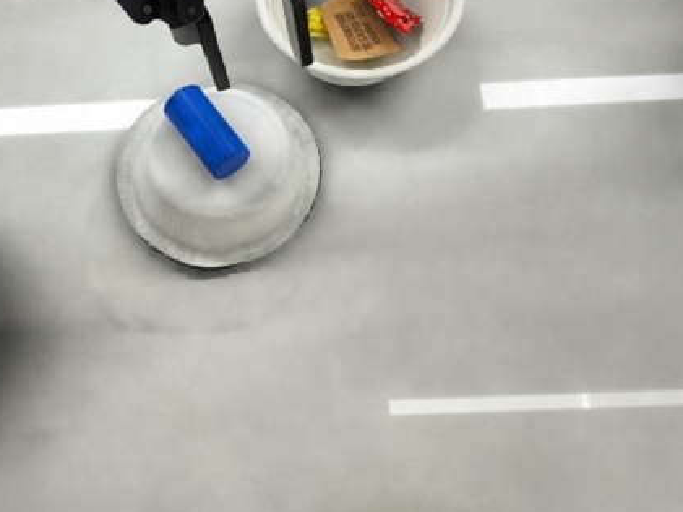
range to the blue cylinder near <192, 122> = 14.8 inches
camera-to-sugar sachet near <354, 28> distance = 18.5 inches
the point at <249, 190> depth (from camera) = 15.7 inches
